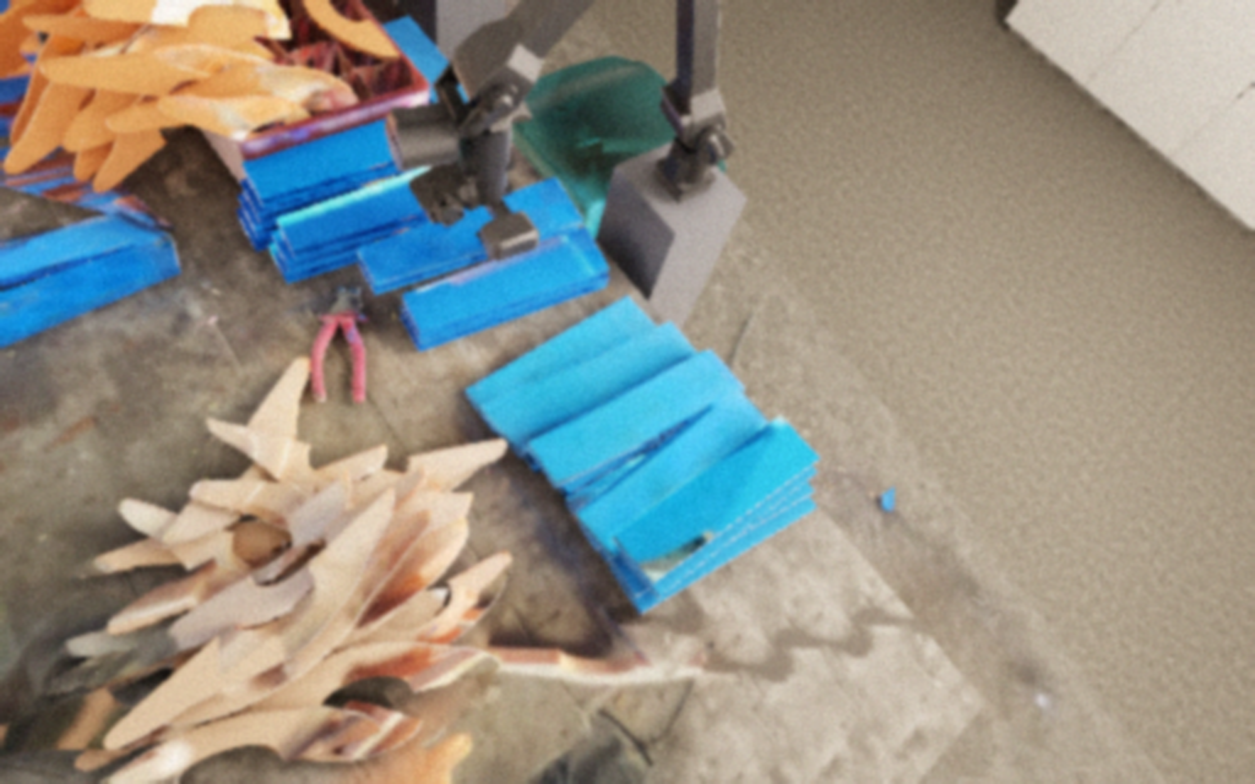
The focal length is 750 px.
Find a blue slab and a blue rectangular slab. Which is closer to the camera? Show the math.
Blue slab: pixel (665, 581), depth ≈ 87.1 cm
Blue rectangular slab: pixel (371, 140), depth ≈ 102.7 cm
Comparison: 87.1 < 102.7
Answer: blue slab
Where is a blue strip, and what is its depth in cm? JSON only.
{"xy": [150, 263], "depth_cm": 95.4}
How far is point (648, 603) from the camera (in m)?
0.885
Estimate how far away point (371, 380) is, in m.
0.962
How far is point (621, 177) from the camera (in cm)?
106.1
